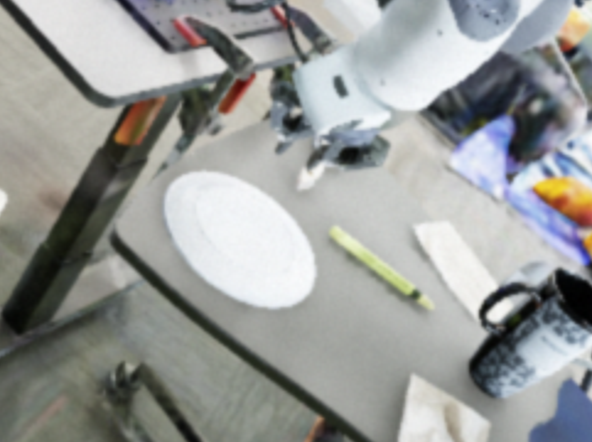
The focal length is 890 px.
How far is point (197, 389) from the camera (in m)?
1.765
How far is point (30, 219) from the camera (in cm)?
182.1
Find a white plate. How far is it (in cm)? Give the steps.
Position in the image: (237, 236)
Edges: (179, 179), (299, 299)
Span in pixels = sqrt((299 - 179)^2 + (299 - 179)^2) = 170 px
Actual span: about 18.7 cm
Depth = focal length * actual span / span in pixels = 890 * 18.7 / 170 = 97.9 cm
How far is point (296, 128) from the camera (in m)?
0.948
